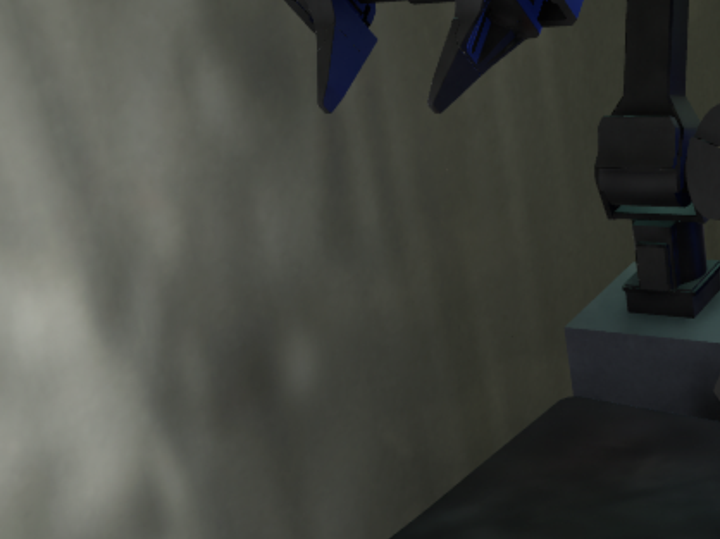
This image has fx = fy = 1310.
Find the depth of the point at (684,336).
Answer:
About 1.060 metres.
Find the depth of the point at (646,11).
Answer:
About 1.042 metres.
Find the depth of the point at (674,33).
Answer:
About 1.037 metres.
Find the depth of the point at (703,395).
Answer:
About 1.066 metres.
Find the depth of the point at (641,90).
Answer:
About 1.049 metres.
